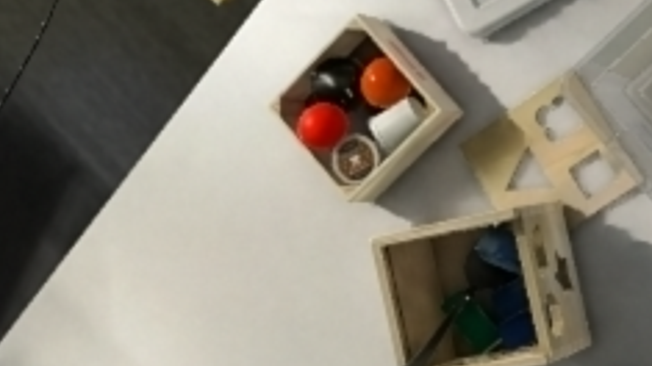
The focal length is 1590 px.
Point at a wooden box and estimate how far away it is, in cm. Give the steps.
Location: (284, 106)
Edge pixels: (310, 160), (413, 58)
Span in the image = √((413 - 310)² + (160 - 58)²) = 145 px
Physical span ≈ 14.1 cm
Distance from the camera = focal length × physical span / span in the image = 1590 × 14.1 / 145 = 154.6 cm
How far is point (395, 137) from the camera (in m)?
1.53
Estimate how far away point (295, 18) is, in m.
1.63
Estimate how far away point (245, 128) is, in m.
1.66
